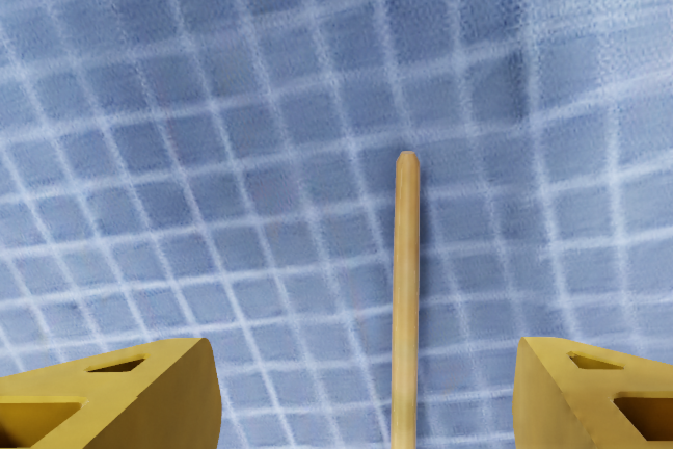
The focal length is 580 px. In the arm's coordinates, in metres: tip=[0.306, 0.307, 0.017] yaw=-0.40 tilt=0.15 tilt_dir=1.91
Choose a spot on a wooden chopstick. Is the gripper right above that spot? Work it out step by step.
Wooden chopstick: at (407, 176)
Going straight down, the gripper lands at: (402, 225)
Gap right in the picture ~ 0.001 m
Gap up in the picture ~ 0.011 m
Picture right, in the arm's axes = (cos(yaw), sin(yaw)) = (cos(-0.40), sin(-0.40)) = (0.921, -0.389)
Picture up, in the arm's axes = (-sin(yaw), cos(yaw)) = (0.389, 0.921)
Move = gap right * picture right + gap up * picture up = 0.001 * (0.921, -0.389) + 0.011 * (0.389, 0.921) = (0.005, 0.010) m
Goal = tip + move = (0.306, 0.307) + (0.005, 0.010) = (0.311, 0.317) m
Length of the move = sqrt(0.005**2 + 0.010**2) = 0.011 m
Lined up (within 0.02 m)? 0.011 < 0.02, so yes
